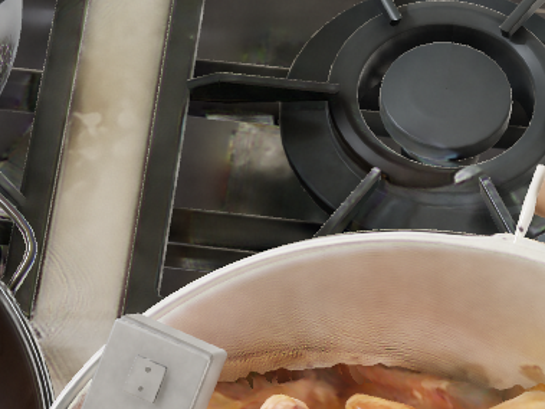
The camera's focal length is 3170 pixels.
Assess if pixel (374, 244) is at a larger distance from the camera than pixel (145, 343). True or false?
True.

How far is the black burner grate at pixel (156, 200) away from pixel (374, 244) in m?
0.22 meters.

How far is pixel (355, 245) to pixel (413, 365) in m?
0.09 meters.

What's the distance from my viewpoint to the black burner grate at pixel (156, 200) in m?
1.68 meters.

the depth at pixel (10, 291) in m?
1.52 meters.

